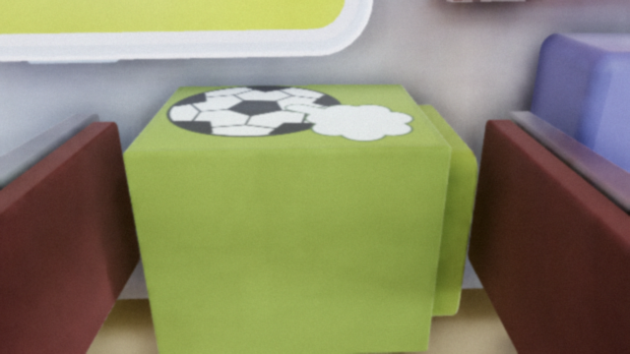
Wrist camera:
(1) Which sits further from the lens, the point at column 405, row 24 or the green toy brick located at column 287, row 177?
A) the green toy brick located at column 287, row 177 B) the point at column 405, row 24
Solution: B
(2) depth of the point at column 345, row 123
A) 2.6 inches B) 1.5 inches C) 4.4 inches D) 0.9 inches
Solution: A
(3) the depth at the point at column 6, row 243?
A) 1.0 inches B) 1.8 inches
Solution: B
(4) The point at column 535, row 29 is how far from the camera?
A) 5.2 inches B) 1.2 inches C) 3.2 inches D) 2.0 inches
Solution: C
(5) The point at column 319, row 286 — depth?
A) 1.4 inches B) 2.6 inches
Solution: B
